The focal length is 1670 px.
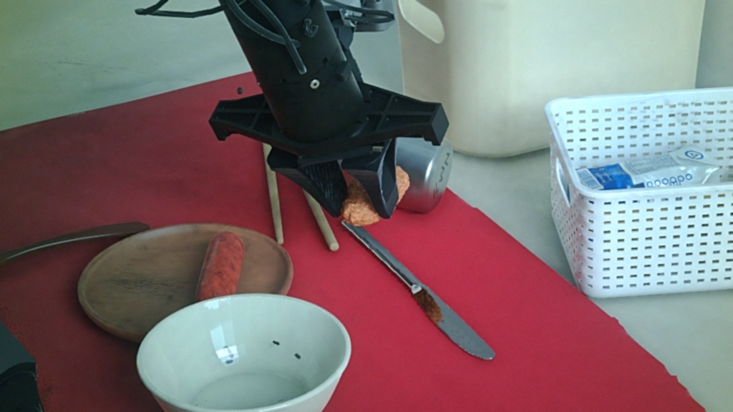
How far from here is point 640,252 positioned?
1.13m

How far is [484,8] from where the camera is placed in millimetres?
1264

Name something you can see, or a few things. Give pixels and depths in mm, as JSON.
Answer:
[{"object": "wooden chopstick", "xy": [332, 242], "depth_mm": 1211}, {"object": "dark brown wooden spoon", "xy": [13, 255], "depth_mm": 1198}, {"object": "white woven basket", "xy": [678, 273], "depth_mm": 1143}, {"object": "silver knife", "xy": [460, 332], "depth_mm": 1109}, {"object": "red sausage", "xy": [219, 257], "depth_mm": 1136}]

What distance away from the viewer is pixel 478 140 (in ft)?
4.36

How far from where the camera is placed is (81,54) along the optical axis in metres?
1.55

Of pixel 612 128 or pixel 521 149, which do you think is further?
pixel 521 149

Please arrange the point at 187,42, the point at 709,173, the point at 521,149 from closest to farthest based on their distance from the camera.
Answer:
1. the point at 709,173
2. the point at 521,149
3. the point at 187,42

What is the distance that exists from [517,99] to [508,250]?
0.16m

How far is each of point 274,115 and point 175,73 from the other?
0.46 metres

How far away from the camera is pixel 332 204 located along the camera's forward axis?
113.4cm

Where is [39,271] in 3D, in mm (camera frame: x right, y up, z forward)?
(-236, -47, 1205)

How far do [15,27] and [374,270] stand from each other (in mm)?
592

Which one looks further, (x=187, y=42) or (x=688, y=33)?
(x=187, y=42)

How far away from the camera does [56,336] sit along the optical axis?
3.705 feet

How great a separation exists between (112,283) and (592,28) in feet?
1.39

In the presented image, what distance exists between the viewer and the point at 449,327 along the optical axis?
1115 millimetres

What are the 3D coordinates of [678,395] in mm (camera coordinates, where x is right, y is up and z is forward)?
(194, -118, 1042)

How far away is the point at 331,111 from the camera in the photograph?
3.441ft
